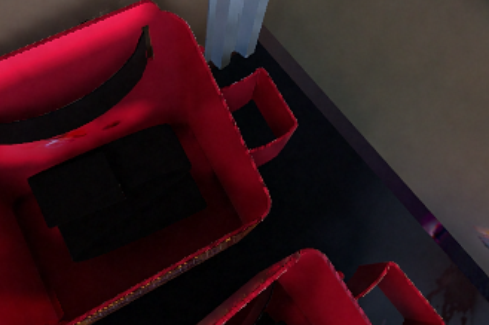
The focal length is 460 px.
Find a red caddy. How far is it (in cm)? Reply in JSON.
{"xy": [103, 221], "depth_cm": 28.2}
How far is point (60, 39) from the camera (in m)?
0.21
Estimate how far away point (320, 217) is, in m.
0.37
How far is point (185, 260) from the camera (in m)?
0.23
